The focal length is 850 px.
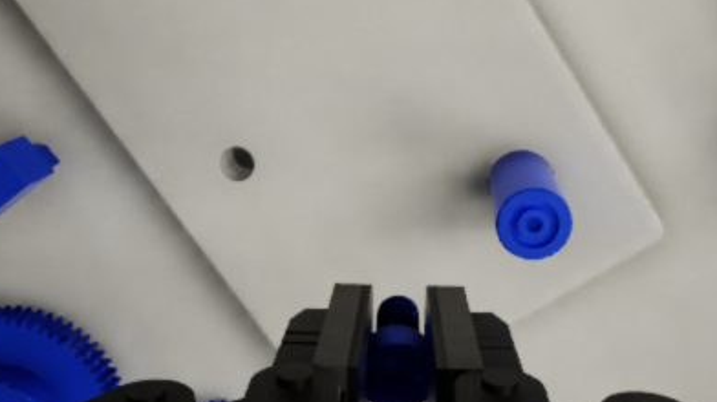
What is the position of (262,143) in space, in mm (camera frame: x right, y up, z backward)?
(-24, 15, -219)

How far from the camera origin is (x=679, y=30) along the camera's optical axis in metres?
0.21

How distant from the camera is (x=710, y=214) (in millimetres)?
224

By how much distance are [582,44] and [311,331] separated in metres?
0.12

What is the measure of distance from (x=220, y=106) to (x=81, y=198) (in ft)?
0.18

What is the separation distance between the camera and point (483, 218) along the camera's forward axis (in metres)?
0.22

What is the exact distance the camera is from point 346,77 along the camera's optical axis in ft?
0.70

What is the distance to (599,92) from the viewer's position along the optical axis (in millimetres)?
219

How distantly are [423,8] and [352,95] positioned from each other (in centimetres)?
2.7

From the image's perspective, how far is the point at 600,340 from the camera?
0.779ft

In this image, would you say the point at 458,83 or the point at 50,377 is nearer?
the point at 458,83

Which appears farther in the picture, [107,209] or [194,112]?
[107,209]

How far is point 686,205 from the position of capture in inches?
8.84

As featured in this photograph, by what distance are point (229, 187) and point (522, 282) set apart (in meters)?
0.08

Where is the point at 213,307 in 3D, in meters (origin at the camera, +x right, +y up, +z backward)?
(-0.042, -0.031, -0.248)

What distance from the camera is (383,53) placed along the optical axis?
0.688 feet

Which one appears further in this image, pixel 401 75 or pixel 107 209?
pixel 107 209
